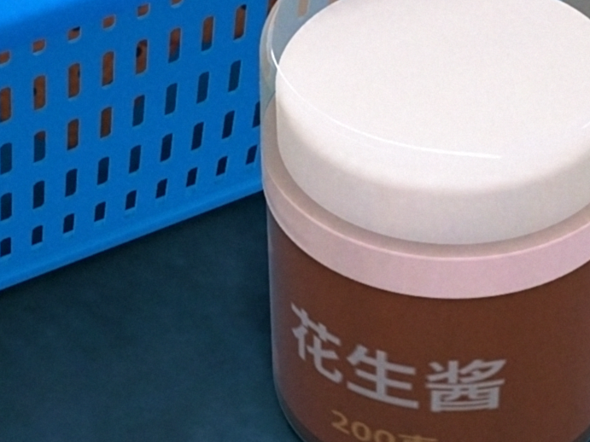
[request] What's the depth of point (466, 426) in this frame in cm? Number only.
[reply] 42.8
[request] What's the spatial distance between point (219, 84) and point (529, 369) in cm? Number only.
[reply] 9.3
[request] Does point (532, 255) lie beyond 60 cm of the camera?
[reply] no
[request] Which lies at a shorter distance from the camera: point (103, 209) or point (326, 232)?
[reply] point (326, 232)
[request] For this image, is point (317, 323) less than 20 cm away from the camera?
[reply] no
